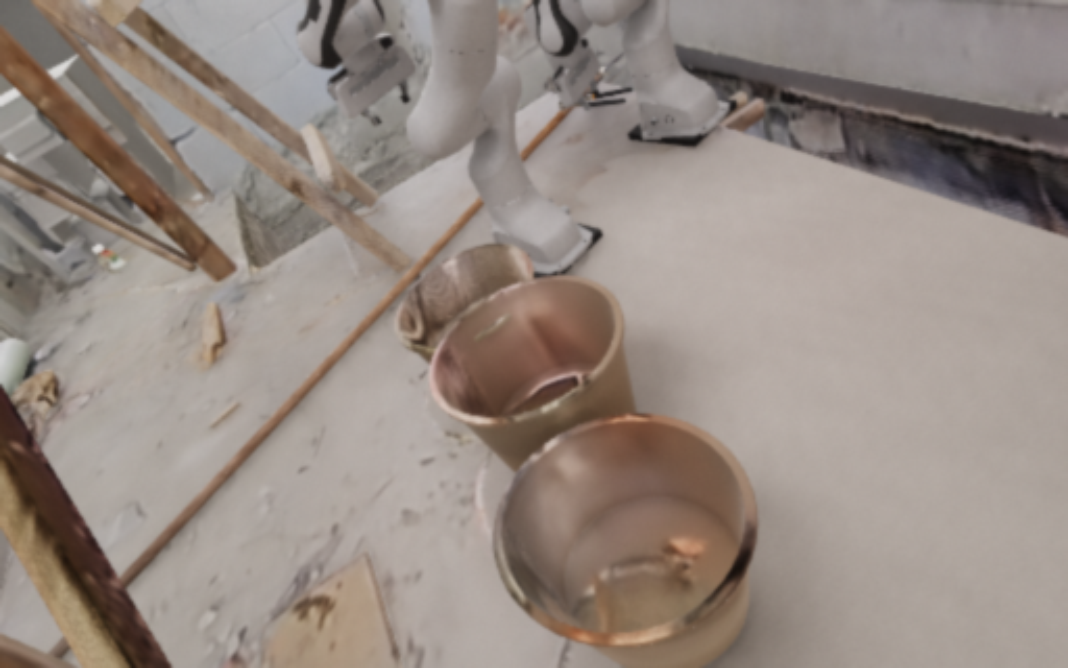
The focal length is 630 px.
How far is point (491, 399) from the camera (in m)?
1.024
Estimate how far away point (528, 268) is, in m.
1.072
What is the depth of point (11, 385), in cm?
189.1
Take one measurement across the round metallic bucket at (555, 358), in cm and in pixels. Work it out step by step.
Real span ≈ 26.7 cm
Edge pixels: (444, 412), (623, 324)
Span in pixels = √((623 − 444)² + (412 − 324)²) = 199 px
